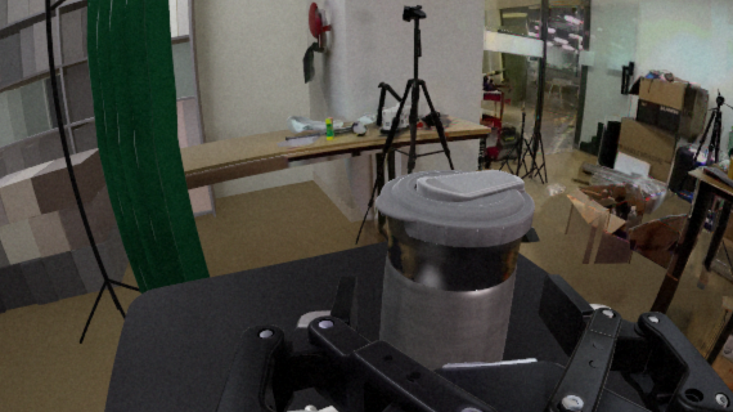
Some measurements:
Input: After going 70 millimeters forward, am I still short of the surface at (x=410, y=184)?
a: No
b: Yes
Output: a
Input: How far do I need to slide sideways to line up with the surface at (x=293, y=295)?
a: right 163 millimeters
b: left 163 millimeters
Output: b
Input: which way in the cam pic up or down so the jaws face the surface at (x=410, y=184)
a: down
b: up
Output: b
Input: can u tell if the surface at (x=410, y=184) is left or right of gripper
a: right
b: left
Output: b
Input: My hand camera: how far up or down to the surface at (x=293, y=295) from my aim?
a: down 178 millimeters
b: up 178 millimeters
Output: a
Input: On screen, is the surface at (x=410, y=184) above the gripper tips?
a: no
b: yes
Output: b
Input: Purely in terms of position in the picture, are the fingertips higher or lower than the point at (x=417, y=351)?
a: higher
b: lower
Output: a
